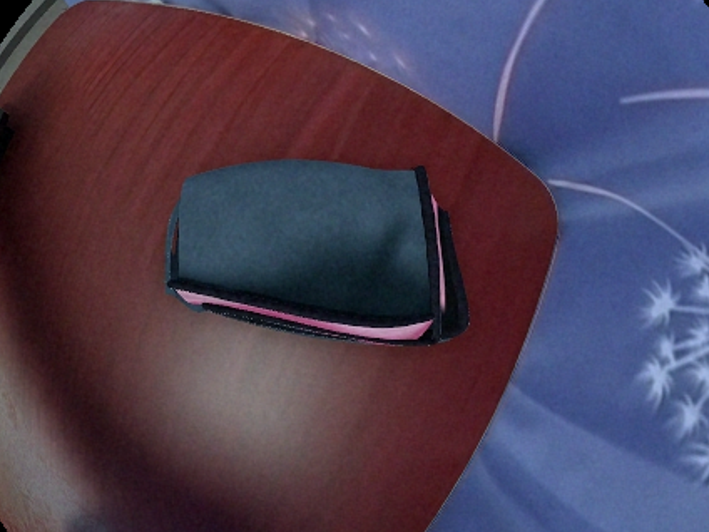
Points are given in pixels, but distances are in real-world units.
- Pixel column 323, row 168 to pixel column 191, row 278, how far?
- ~9.2 centimeters
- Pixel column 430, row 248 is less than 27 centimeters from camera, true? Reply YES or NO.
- YES
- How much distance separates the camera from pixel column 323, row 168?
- Approximately 15.7 centimeters.
